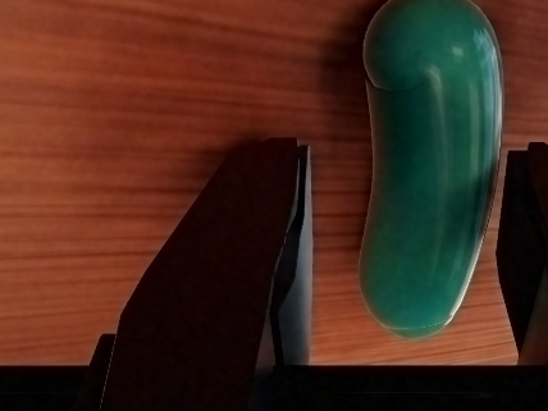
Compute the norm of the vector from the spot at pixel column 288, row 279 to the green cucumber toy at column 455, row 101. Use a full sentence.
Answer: In the real scene, the spot at pixel column 288, row 279 and the green cucumber toy at column 455, row 101 are separated by 3.5 centimetres, point to point.
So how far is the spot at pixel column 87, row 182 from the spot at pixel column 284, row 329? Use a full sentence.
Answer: Measured point to point, the spot at pixel column 87, row 182 and the spot at pixel column 284, row 329 are 4.3 centimetres apart.
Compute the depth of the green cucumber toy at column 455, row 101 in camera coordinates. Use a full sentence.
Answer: The green cucumber toy at column 455, row 101 is at a depth of 8.2 centimetres.
